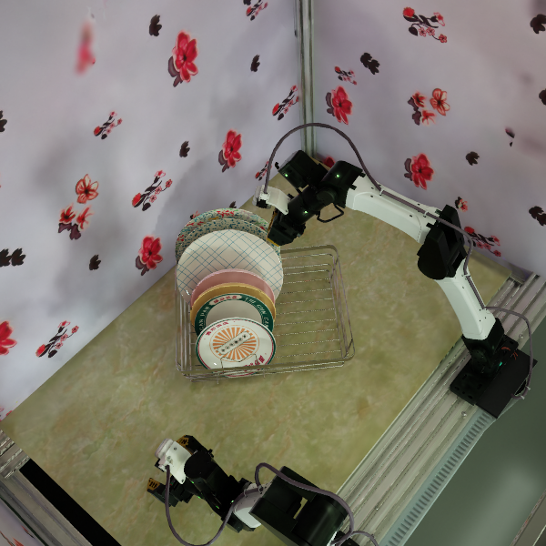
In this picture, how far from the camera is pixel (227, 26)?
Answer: 152 cm
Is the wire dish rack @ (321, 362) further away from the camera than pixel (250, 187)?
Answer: no
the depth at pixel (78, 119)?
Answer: 133 cm
